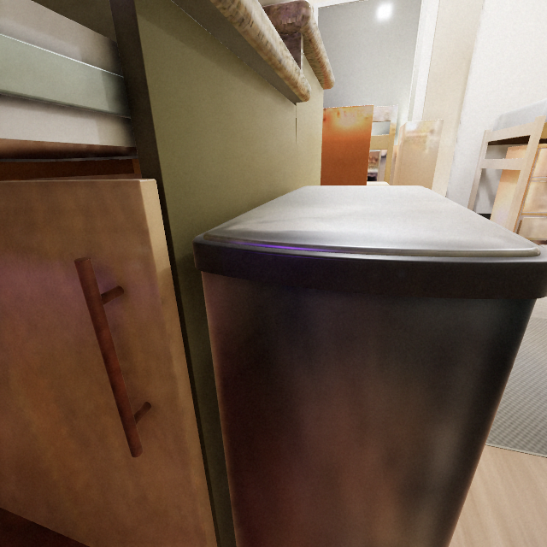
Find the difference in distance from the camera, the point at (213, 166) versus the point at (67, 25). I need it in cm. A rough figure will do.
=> 12
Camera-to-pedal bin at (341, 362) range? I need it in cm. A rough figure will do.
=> 19
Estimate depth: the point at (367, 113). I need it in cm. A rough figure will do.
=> 126
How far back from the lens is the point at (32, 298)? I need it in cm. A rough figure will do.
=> 28
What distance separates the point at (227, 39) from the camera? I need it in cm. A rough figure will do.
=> 28
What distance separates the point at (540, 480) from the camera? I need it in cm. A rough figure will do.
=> 65
